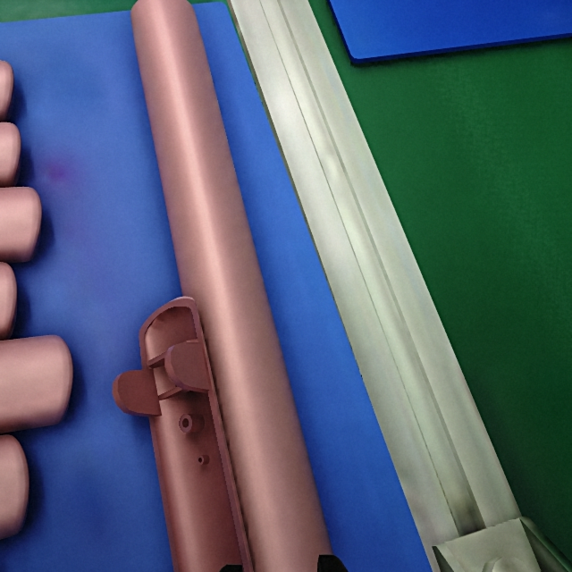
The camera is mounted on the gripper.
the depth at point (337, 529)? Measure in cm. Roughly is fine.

Approx. 19 cm

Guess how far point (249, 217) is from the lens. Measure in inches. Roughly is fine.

Approx. 9 in

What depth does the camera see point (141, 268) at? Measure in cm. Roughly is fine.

Approx. 22 cm

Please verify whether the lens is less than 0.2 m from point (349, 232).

No

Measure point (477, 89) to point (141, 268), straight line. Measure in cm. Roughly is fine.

Approx. 19 cm

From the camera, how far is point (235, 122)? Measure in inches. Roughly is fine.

Approx. 10 in

